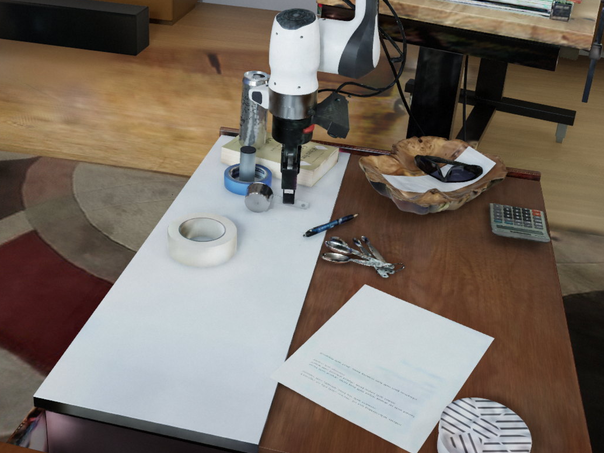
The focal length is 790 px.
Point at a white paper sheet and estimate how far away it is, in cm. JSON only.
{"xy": [402, 355], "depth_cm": 112.3}
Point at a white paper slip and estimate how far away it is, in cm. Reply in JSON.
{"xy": [414, 184], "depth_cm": 156.0}
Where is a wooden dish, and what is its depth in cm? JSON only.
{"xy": [400, 167], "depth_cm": 160.4}
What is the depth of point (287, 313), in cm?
119.4
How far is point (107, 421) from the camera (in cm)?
99.6
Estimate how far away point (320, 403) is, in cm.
102.6
